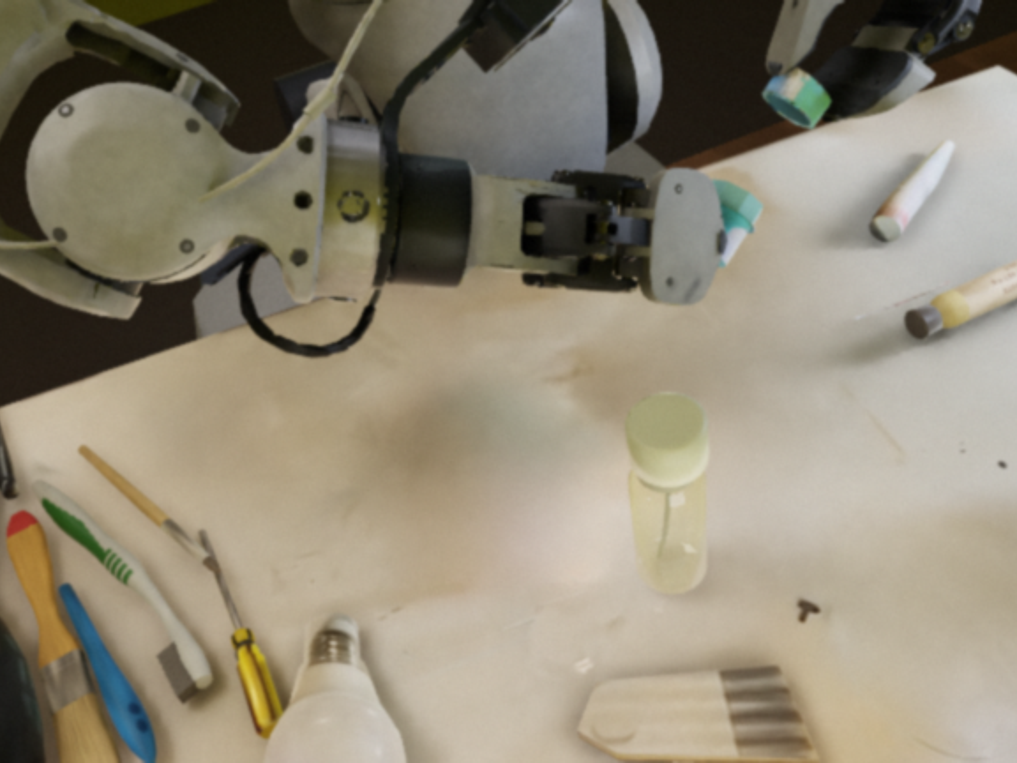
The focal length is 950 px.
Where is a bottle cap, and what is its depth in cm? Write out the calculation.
Pixel: (655, 430)
Edges: (664, 392), (669, 487)
Size in pixels = sqrt((669 - 664)^2 + (487 - 392)^2) = 95 px
True size ≈ 3.6 cm
Depth = focal length * true size / size in pixels = 950 * 3.6 / 95 = 36.0 cm
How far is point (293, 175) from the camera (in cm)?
36.6
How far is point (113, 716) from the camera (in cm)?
40.8
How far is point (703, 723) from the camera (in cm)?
36.6
